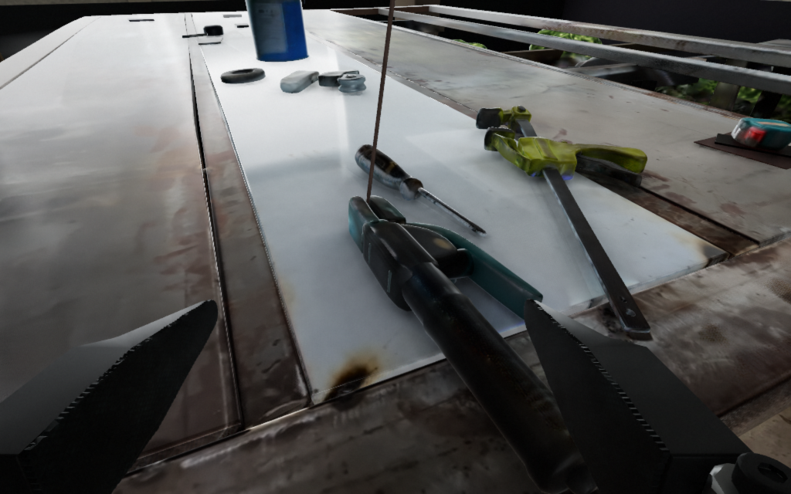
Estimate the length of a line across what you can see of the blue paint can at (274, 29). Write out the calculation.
True size ~ 15.2 cm
Opposite edges: (251, 33), (304, 25)
Apparent size = sqrt((304 - 251)**2 + (33 - 25)**2) = 54 px
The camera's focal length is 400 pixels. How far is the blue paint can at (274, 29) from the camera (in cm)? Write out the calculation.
Depth = focal length * true size / apparent size = 400 * 15.2 / 54 = 112.6 cm
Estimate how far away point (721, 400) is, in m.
0.255
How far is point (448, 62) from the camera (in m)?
1.228
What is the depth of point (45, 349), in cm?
28.4
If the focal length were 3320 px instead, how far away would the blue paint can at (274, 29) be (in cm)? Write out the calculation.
Depth = focal length * true size / apparent size = 3320 * 15.2 / 54 = 934.5 cm
